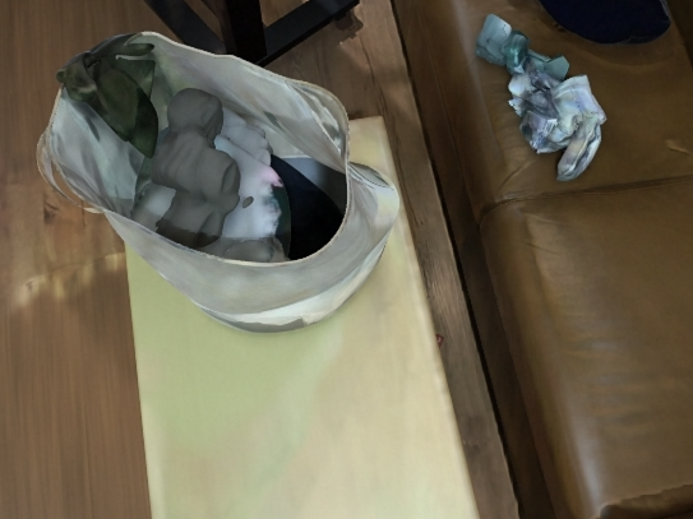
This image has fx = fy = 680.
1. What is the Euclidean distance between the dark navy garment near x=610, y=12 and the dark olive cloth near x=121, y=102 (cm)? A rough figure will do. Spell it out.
Ninety-three centimetres.
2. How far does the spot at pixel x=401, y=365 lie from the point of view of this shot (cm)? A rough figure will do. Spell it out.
One hundred fourteen centimetres.
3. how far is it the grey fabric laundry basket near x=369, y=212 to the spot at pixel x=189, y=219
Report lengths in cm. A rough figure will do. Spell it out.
Twenty-six centimetres.
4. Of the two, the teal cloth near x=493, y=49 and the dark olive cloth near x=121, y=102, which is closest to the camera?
The dark olive cloth.
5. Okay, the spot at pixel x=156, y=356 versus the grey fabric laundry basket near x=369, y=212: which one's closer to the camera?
The grey fabric laundry basket near x=369, y=212.
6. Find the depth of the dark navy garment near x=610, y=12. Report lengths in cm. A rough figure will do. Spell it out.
One hundred twenty-nine centimetres.
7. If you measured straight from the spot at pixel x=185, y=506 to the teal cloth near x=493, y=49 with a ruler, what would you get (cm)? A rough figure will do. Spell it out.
Ninety-seven centimetres.
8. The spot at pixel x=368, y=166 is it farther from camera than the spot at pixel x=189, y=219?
Yes.
